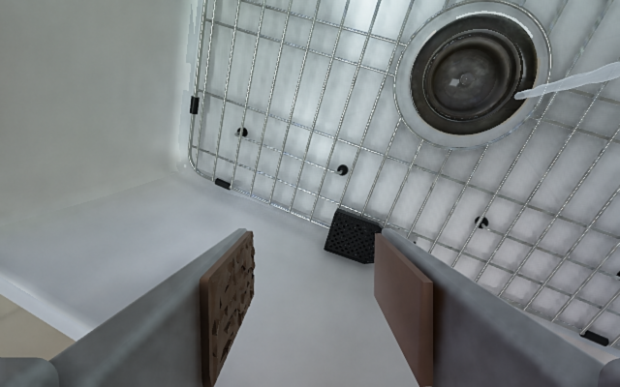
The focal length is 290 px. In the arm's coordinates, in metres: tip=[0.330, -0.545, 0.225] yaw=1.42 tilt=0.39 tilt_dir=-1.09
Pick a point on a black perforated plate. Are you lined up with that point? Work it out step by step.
Black perforated plate: pixel (350, 228)
Where the gripper would land: (377, 154)
Error right in the picture ~ -0.021 m
Error up in the picture ~ -0.079 m
Picture right, in the arm's axes = (cos(yaw), sin(yaw)) = (cos(1.42), sin(1.42)) = (0.150, 0.989)
Picture up, in the arm's axes = (-sin(yaw), cos(yaw)) = (-0.989, 0.150)
Move = error right * picture right + error up * picture up = -0.021 * (0.150, 0.989) + (-0.079) * (-0.989, 0.150) = (0.075, -0.033) m
Target = tip + move = (0.330, -0.545) + (0.075, -0.033) = (0.405, -0.578) m
Distance to move = sqrt(0.075**2 + (-0.033)**2) = 0.082 m
Lined up (within 0.02 m)? 0.082 >= 0.02, so no
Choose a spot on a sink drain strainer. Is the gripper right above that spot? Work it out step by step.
Sink drain strainer: pixel (476, 81)
Where the gripper would land: (377, 154)
Error right in the picture ~ 0.092 m
Error up in the picture ~ 0.076 m
Picture right, in the arm's axes = (cos(yaw), sin(yaw)) = (cos(1.42), sin(1.42)) = (0.150, 0.989)
Picture up, in the arm's axes = (-sin(yaw), cos(yaw)) = (-0.989, 0.150)
Move = error right * picture right + error up * picture up = 0.092 * (0.150, 0.989) + 0.076 * (-0.989, 0.150) = (-0.061, 0.102) m
Target = tip + move = (0.330, -0.545) + (-0.061, 0.102) = (0.269, -0.443) m
Distance to move = sqrt((-0.061)**2 + 0.102**2) = 0.119 m
Lined up (within 0.02 m)? 0.119 >= 0.02, so no
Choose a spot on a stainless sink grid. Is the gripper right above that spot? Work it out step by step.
Stainless sink grid: pixel (479, 223)
Where the gripper would land: (377, 154)
Error right in the picture ~ 0.105 m
Error up in the picture ~ -0.059 m
Picture right, in the arm's axes = (cos(yaw), sin(yaw)) = (cos(1.42), sin(1.42)) = (0.150, 0.989)
Picture up, in the arm's axes = (-sin(yaw), cos(yaw)) = (-0.989, 0.150)
Move = error right * picture right + error up * picture up = 0.105 * (0.150, 0.989) + (-0.059) * (-0.989, 0.150) = (0.074, 0.095) m
Target = tip + move = (0.330, -0.545) + (0.074, 0.095) = (0.404, -0.450) m
Distance to move = sqrt(0.074**2 + 0.095**2) = 0.120 m
Lined up (within 0.02 m)? 0.120 >= 0.02, so no
